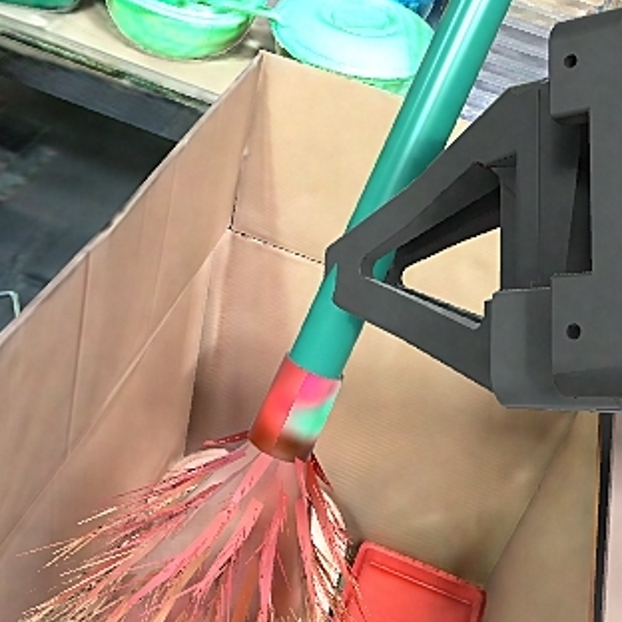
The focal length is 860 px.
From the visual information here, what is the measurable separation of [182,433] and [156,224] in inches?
21.46

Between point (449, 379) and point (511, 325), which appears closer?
point (511, 325)

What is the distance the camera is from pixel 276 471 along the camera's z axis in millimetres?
230

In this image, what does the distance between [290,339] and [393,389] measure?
0.448 ft

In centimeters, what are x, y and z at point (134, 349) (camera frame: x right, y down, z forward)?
(-15.0, 3.1, 78.2)

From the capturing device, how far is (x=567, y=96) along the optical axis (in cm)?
13.4

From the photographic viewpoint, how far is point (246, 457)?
0.762ft

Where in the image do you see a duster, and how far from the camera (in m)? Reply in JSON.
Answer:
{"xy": [236, 601], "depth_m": 0.225}

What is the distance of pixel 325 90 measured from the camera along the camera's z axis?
0.816 metres

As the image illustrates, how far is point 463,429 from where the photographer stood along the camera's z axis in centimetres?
103.2

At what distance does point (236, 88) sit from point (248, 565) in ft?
1.968

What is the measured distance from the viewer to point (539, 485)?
1.043m

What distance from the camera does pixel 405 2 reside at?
1.050 m

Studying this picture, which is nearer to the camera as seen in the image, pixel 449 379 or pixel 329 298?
pixel 329 298

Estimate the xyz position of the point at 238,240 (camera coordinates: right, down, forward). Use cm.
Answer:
(-7.9, -8.1, 97.2)

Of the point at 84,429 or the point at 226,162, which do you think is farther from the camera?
the point at 226,162

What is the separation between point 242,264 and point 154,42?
26.6cm

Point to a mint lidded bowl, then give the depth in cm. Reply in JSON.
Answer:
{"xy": [331, 36], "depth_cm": 92.5}

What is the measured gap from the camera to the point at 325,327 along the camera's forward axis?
22.3cm
